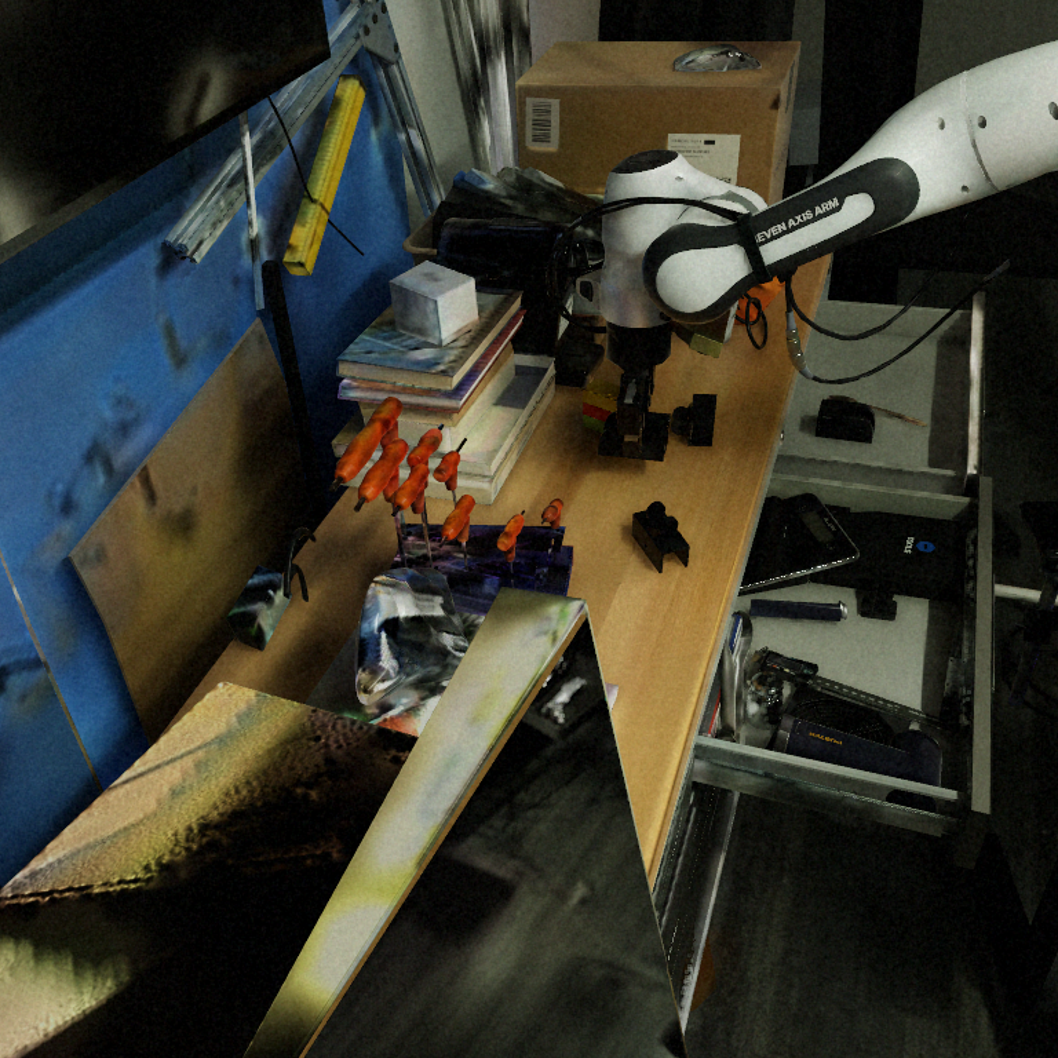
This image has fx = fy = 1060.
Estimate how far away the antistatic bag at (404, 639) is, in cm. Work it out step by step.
Real size ~ 11.0 cm
Edges: (383, 571), (418, 684)
Size in the image = sqrt((418 - 383)**2 + (684 - 571)**2) = 118 px
Depth = focal length * real size / size in the image = 1060 * 11.0 / 118 = 98.8 cm
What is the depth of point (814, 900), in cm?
189.3
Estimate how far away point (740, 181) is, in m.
1.677
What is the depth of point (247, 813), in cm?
74.9
